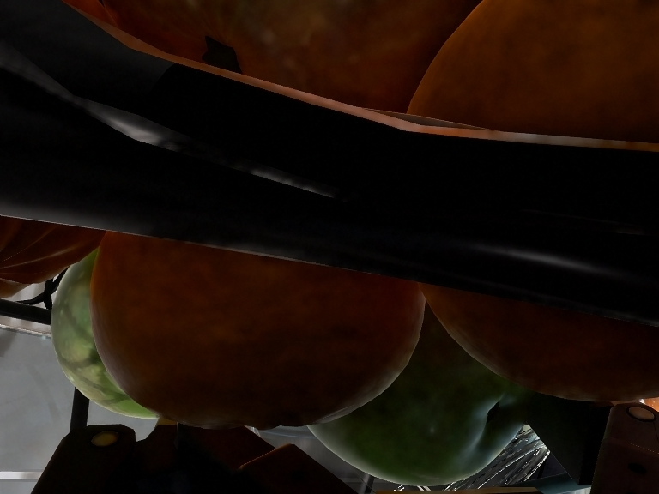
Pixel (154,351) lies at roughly 2.5 inches from the camera.
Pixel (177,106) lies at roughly 0.8 inches from the camera.
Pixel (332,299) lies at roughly 2.5 inches from the camera.
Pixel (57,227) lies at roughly 2.6 inches from the camera.
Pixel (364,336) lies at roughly 2.6 inches from the camera.
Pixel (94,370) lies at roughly 6.5 inches from the camera.
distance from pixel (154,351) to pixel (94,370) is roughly 4.7 inches
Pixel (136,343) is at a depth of 2.5 inches.
